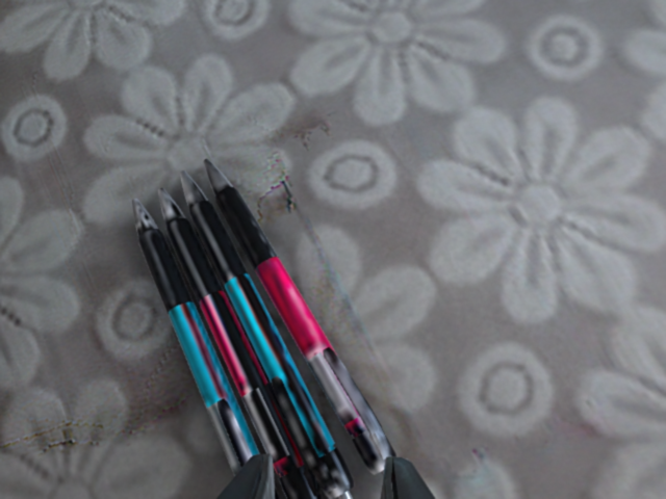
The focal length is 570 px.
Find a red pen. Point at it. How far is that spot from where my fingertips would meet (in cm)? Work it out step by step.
Where the fingertips would meet: at (324, 490), depth: about 9.6 cm
Red pen: at (288, 468), depth: about 19.2 cm
Ahead = object depth - fingertip depth = 19.2 - 9.6 = 9.6 cm
Right of the fingertips: about -1.3 cm
Down from the fingertips: about 3.3 cm
Distance = sqrt(ahead^2 + right^2 + down^2) = sqrt(9.6^2 + (-1.3)^2 + 3.3^2) = 10.2 cm
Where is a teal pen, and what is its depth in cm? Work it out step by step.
Location: (223, 394)
Opposite edges: (200, 392), (228, 381)
Span in pixels = sqrt((228 - 200)^2 + (392 - 381)^2) = 30 px
Physical span: about 1.1 cm
Distance = focal length * physical span / span in pixels = 570 * 1.1 / 30 = 20.9 cm
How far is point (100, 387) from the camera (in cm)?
21.4
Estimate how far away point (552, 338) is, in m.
0.205
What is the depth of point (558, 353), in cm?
20.4
